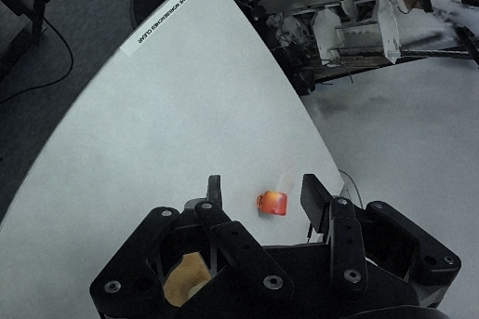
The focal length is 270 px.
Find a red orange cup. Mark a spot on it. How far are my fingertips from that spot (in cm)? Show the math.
Where the fingertips would meet: at (261, 186), depth ≈ 17.2 cm
Red orange cup: at (270, 197), depth ≈ 55.1 cm
Ahead = object depth − fingertip depth = 55.1 − 17.2 = 37.9 cm
Right of the fingertips ≈ 7.7 cm
Down from the fingertips ≈ 4.5 cm
Straight-line distance = √(ahead² + right² + down²) = √(37.9² + 7.7² + 4.5²) = 38.9 cm
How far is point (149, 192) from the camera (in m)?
0.408
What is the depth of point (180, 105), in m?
0.413
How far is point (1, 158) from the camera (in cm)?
35.2
